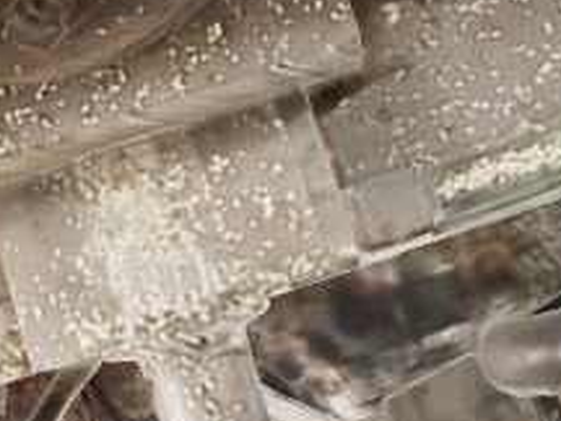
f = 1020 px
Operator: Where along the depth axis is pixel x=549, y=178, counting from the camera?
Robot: approx. 24.1 centimeters
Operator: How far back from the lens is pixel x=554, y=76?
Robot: approx. 24.2 centimeters
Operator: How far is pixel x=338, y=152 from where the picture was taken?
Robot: approx. 24.7 centimeters
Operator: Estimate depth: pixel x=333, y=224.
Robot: approx. 23.2 centimeters
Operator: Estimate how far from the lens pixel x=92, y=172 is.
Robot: approx. 23.8 centimeters
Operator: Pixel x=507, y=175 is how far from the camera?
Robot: approx. 24.5 centimeters
